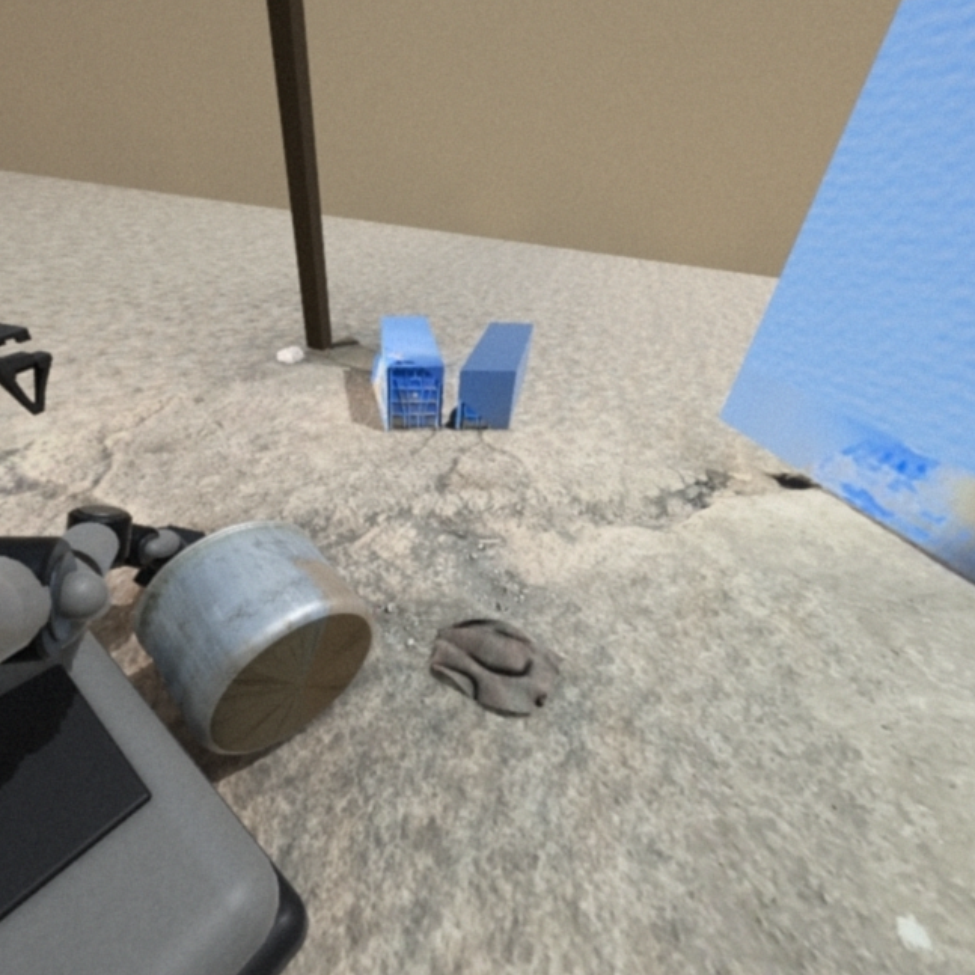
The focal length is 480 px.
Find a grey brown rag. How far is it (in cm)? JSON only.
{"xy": [511, 665], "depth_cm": 74.0}
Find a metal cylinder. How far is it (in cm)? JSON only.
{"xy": [296, 630], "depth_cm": 52.8}
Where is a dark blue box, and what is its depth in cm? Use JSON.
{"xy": [489, 385], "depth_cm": 131.3}
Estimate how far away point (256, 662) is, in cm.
50.8
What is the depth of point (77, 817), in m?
0.391
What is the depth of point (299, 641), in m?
0.539
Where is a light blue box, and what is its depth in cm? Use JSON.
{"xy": [407, 404], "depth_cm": 131.1}
